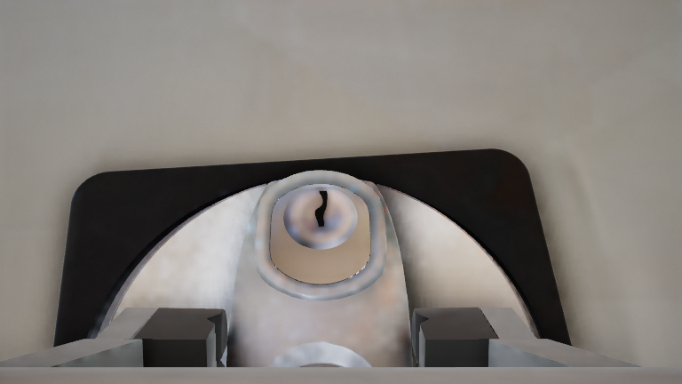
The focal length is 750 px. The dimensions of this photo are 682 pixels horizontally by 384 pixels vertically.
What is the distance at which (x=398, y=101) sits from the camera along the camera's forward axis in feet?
0.517

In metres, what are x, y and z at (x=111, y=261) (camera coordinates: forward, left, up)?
(0.133, 0.041, -0.012)

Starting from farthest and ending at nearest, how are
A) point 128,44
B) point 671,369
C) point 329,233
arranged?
point 128,44 → point 329,233 → point 671,369

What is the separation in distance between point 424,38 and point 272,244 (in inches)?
2.73

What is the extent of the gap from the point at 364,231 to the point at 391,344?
1.9cm

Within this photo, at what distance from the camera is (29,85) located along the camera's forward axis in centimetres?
15.9

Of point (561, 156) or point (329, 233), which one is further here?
point (561, 156)

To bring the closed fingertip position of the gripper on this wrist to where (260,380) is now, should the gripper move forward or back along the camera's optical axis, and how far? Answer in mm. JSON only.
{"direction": "back", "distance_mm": 58}

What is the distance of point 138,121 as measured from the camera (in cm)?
15.4

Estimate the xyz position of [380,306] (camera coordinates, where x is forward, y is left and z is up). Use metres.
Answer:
(0.116, -0.006, -0.018)

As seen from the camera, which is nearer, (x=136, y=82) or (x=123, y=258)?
(x=123, y=258)

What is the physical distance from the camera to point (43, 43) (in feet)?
0.541

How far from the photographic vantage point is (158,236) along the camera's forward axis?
0.136 metres

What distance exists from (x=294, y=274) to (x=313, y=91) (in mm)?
54

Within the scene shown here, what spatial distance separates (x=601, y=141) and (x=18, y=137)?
11.8 centimetres

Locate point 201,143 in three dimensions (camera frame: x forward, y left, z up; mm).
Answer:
(152, 28, 10)

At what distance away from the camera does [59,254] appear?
138 millimetres

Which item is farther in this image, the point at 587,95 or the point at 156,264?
the point at 587,95

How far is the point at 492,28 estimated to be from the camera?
6.64 inches

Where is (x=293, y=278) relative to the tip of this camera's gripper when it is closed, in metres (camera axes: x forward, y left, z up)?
(0.001, 0.004, 0.011)

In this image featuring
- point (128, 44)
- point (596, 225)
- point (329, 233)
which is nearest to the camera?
point (329, 233)

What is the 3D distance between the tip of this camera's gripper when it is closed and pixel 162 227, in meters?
0.040

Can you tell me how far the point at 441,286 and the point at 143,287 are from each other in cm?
5.2

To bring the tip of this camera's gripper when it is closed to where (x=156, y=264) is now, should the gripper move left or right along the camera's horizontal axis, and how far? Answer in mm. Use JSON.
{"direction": "left", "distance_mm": 29}

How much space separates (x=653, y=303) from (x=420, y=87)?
6.3cm

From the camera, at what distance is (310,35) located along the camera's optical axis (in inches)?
6.57

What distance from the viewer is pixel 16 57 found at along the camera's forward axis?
0.534 ft
